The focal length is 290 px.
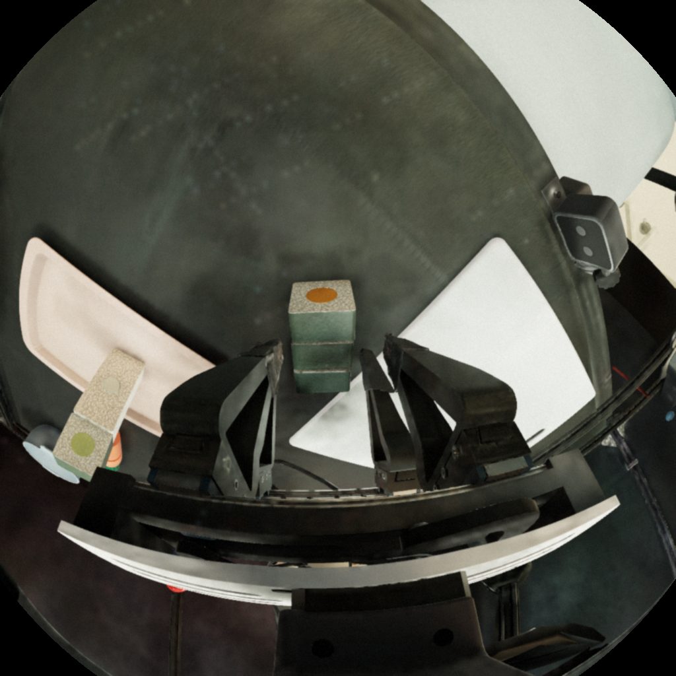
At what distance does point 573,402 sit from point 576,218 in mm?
305

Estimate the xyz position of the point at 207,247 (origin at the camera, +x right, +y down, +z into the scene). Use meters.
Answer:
(-0.081, -0.056, 0.159)

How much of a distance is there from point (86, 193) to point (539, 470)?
0.270 m

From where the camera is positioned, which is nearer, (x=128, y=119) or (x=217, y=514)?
(x=217, y=514)

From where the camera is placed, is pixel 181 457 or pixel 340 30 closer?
pixel 181 457

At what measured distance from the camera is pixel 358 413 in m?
0.261

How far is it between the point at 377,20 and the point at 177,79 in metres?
0.112

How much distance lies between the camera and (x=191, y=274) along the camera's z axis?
0.555 feet

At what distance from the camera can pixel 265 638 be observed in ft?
1.166

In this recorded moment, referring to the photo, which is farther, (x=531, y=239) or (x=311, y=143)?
(x=531, y=239)

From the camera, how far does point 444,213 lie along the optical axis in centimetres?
15.7

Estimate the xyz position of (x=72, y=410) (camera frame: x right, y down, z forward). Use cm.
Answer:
(-35.4, 9.7, 25.5)

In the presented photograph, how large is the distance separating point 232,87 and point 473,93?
13.4 centimetres

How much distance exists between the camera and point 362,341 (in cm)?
21.4

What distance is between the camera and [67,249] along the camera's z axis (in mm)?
140

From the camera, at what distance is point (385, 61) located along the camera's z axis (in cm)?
9.9

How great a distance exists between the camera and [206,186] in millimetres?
136

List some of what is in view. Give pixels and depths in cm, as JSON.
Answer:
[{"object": "sushi slice", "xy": [320, 350], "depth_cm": 16.8}]
